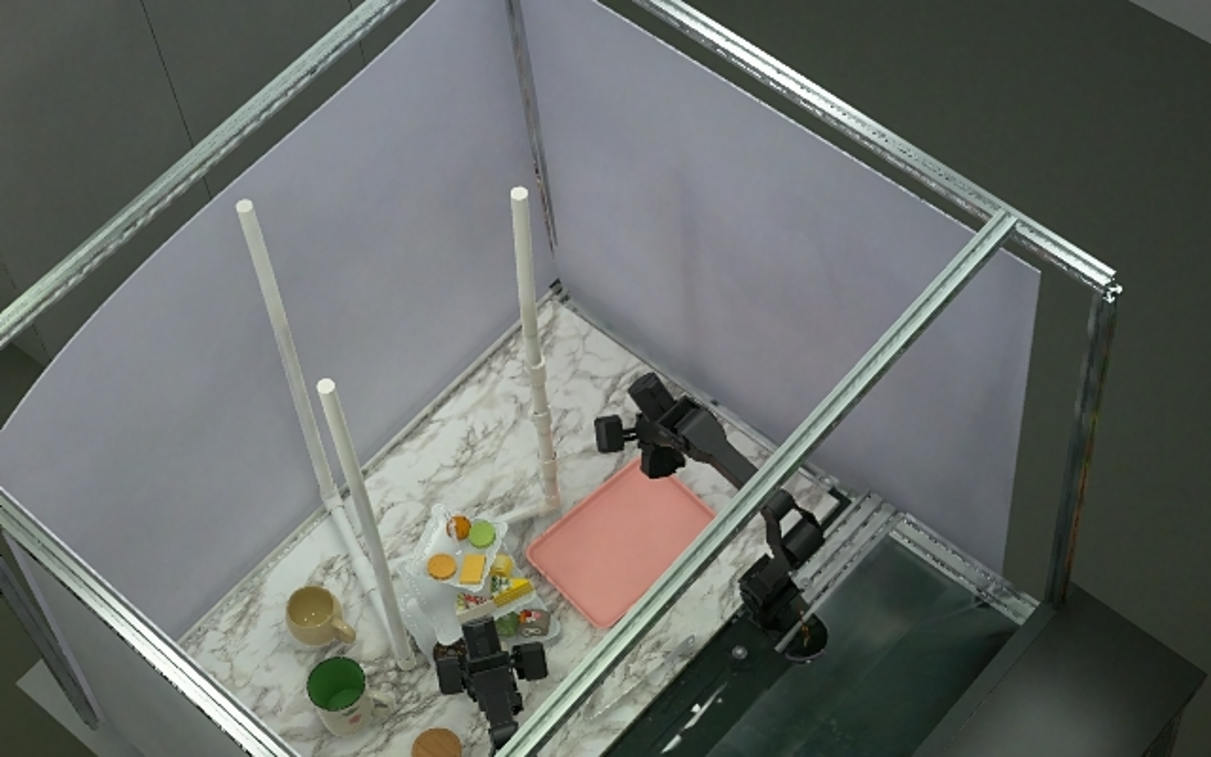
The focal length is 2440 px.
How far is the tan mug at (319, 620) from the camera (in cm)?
439.2
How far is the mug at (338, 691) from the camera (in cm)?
447.3
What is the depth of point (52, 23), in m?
4.971
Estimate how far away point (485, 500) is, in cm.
449.4
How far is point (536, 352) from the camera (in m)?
4.042
